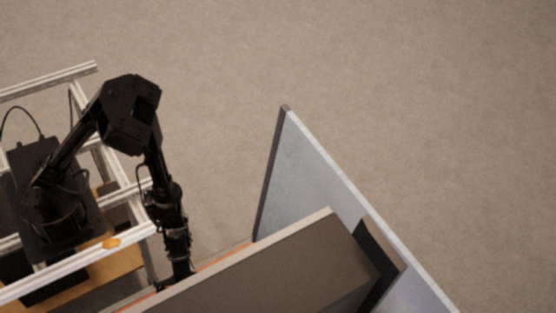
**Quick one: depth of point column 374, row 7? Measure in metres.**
Around 2.28 m

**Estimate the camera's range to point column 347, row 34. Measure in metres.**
Around 2.16 m

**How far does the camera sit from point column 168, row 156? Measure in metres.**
Around 1.72 m

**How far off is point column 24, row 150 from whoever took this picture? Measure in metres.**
Around 0.90 m

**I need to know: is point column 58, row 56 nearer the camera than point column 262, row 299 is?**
No

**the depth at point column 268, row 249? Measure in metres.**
Around 0.46 m

